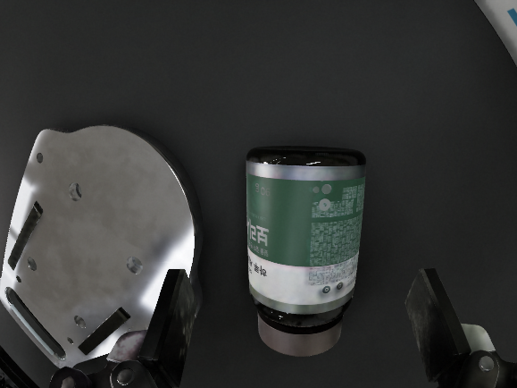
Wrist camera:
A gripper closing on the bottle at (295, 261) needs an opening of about 5.8 cm.
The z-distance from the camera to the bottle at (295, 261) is 13.4 cm.
